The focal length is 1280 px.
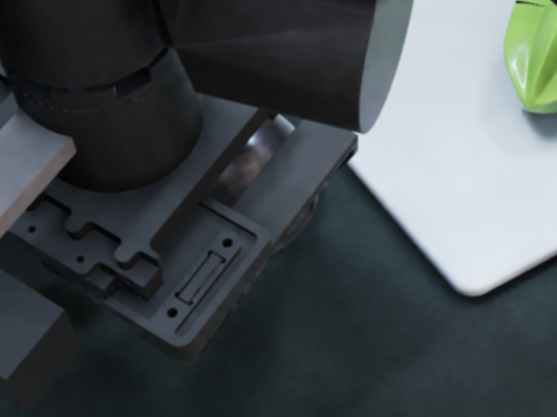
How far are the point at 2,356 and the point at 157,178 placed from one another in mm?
88

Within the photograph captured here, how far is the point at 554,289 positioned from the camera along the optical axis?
0.506 metres

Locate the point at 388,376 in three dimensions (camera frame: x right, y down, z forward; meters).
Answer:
(0.042, 0.064, 0.482)

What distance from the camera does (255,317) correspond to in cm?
49.9

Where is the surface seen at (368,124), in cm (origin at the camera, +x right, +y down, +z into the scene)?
(2.4, -2.2, 34.0)

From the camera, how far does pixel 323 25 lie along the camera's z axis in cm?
31.2

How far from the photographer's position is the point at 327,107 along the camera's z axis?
32.4cm

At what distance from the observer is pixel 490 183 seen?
0.530 metres

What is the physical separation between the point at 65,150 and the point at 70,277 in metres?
0.050

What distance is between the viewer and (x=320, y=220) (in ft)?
1.732

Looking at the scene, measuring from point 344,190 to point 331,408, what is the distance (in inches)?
4.10

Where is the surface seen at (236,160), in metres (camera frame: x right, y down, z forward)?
(-0.016, -0.019, 0.501)

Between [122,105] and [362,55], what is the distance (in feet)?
0.296

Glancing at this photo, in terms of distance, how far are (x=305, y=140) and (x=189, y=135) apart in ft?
0.168

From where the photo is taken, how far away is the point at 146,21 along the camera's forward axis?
1.151ft

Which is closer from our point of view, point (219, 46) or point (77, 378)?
point (219, 46)

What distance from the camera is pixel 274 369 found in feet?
1.589

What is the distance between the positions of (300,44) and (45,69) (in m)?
0.081

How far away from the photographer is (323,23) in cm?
31.2
